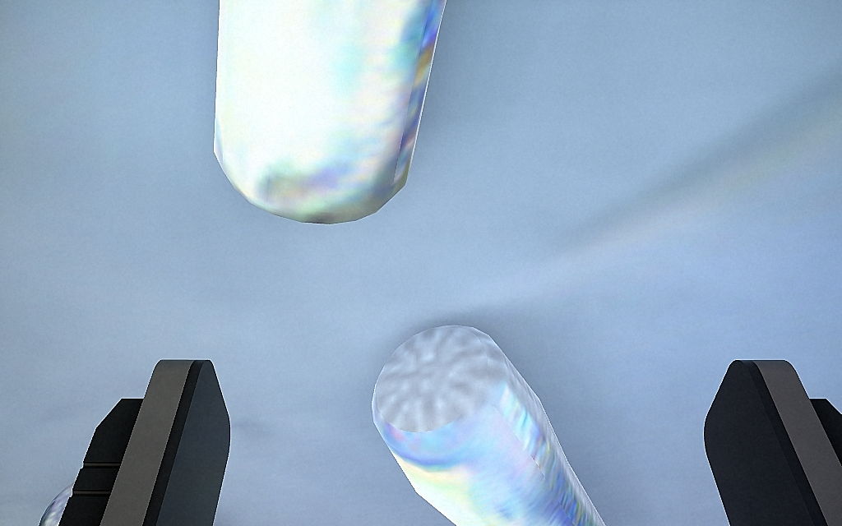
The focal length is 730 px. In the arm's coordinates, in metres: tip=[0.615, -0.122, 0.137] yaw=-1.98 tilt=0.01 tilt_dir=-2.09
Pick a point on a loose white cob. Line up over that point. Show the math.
Loose white cob: at (472, 408)
Going straight down, the gripper lands at: (449, 86)
Offset right in the picture ≈ 0.008 m
Offset up in the picture ≈ -0.079 m
Picture right, in the arm's axes = (cos(yaw), sin(yaw)) = (cos(-1.98), sin(-1.98)) = (-0.398, -0.917)
Picture up, in the arm's axes = (-sin(yaw), cos(yaw)) = (0.917, -0.398)
Move = offset right * picture right + offset up * picture up = 0.008 * (-0.398, -0.917) + (-0.079) * (0.917, -0.398) = (-0.076, 0.024) m
New position = tip + move = (0.615, -0.122) + (-0.076, 0.024) = (0.539, -0.098) m
Length of the move = sqrt((-0.076)^2 + 0.024^2) = 0.080 m
Lined up before the move (within 0.02 m)? 0.080 >= 0.02, so no
